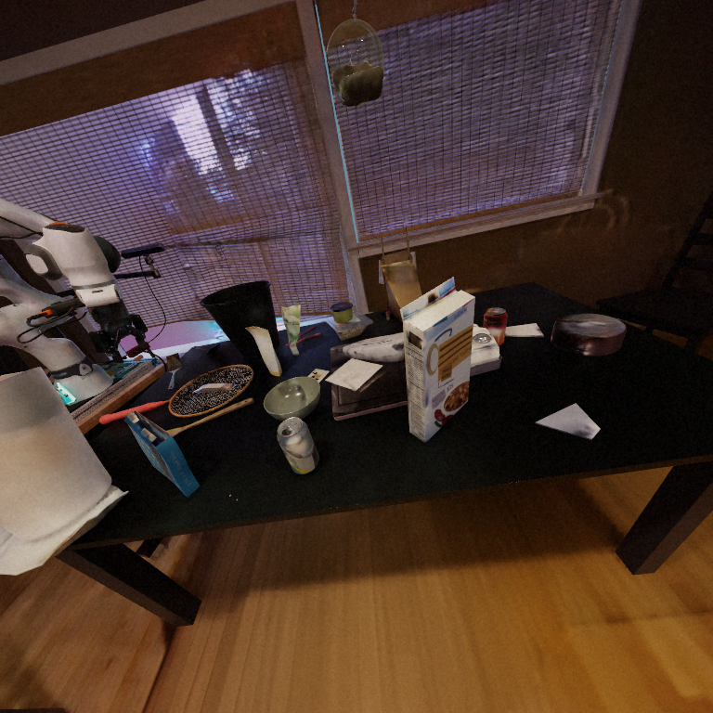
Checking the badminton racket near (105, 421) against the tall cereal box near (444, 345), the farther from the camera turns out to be the badminton racket.
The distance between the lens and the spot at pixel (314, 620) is 94.0 cm.
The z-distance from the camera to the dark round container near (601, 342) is 70.2 cm.
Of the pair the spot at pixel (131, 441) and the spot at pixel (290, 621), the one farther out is the spot at pixel (290, 621).
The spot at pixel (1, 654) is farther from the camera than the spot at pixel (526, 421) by 44.4 cm.
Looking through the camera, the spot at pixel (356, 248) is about 162.9 cm away.
